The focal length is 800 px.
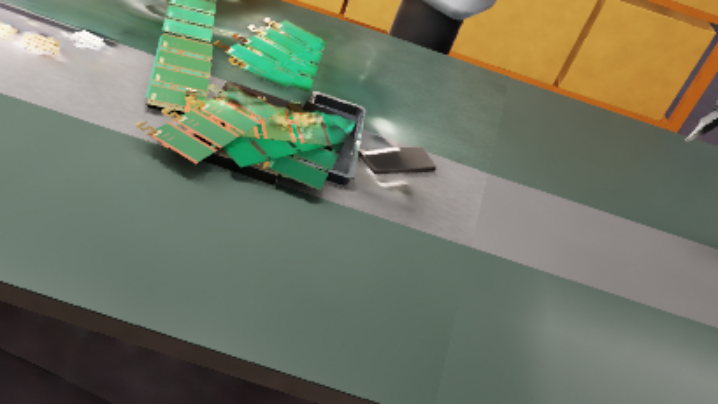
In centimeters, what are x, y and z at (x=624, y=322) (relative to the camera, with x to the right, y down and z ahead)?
(33.3, 14.9, 105.5)

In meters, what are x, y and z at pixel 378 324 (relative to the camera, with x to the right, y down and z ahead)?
(0.020, 0.134, 0.907)

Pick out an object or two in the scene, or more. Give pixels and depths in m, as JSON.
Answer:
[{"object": "green boards", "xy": [241, 122], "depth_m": 1.077}]

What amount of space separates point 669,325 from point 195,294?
0.62m

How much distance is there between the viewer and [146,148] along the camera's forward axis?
1.01 metres

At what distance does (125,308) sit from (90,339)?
94.0 centimetres

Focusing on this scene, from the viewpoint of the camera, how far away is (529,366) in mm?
936

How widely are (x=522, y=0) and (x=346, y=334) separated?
2.35 m

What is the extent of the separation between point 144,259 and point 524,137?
0.73m

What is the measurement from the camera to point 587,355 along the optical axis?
98.2cm

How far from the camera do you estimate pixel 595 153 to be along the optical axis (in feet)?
4.57

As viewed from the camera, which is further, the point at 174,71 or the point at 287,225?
the point at 174,71

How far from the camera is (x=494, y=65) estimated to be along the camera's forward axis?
313.7cm

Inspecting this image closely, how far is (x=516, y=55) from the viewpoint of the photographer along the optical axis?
3096mm

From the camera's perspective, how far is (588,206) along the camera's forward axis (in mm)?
1249

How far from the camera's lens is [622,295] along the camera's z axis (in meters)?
1.10

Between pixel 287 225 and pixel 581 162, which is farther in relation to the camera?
pixel 581 162

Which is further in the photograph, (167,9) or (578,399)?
(167,9)
